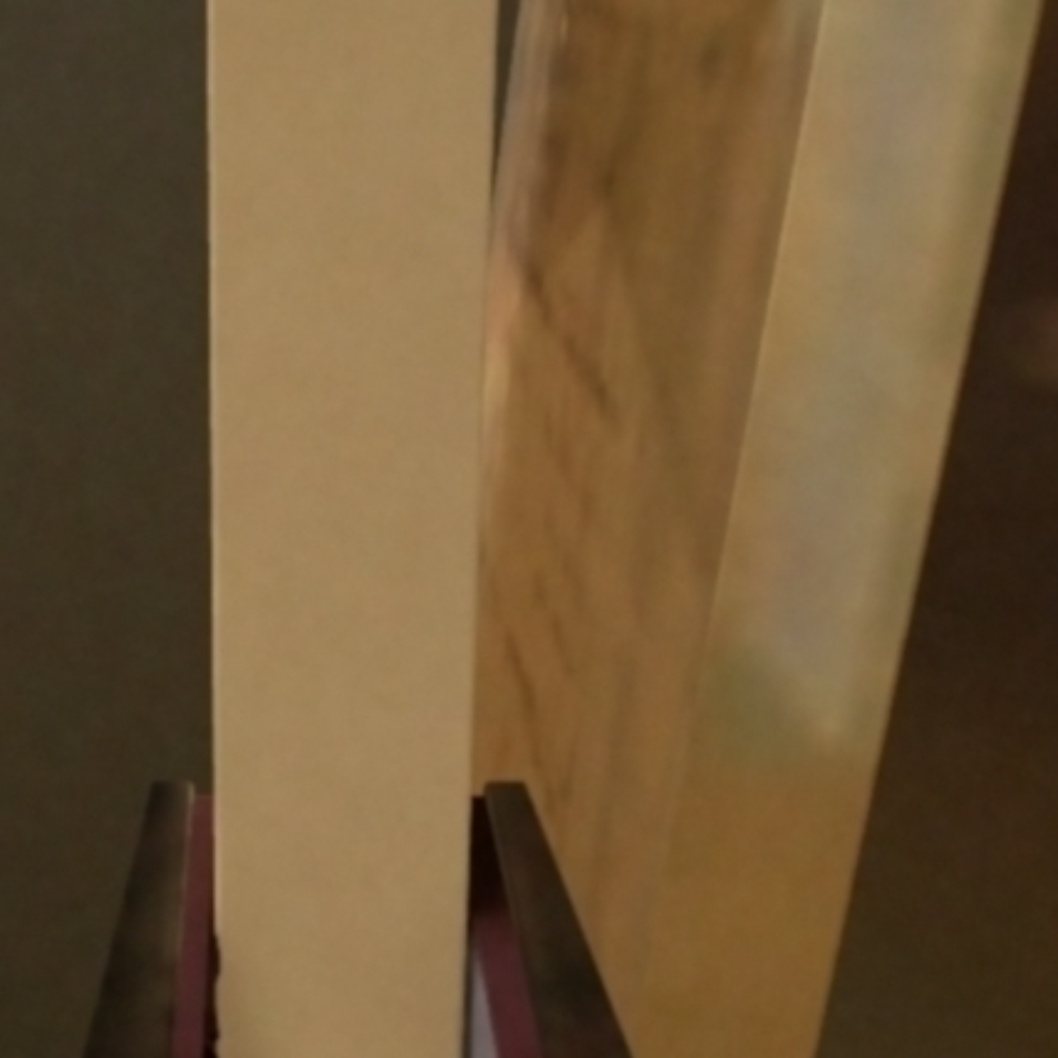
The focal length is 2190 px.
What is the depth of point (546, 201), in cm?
35.3
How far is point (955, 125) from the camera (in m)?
0.21
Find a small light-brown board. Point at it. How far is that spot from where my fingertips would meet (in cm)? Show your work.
Where the fingertips would meet: pixel (337, 904), depth: about 18.8 cm
Small light-brown board: pixel (365, 469), depth: about 15.1 cm
Ahead = object depth - fingertip depth = 15.1 - 18.8 = -3.7 cm
Right of the fingertips: about 0.1 cm
Down from the fingertips: about -3.5 cm
Total distance = sqrt(ahead^2 + right^2 + down^2) = sqrt((-3.7)^2 + 0.1^2 + (-3.5)^2) = 5.1 cm
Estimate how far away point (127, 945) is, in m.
0.16
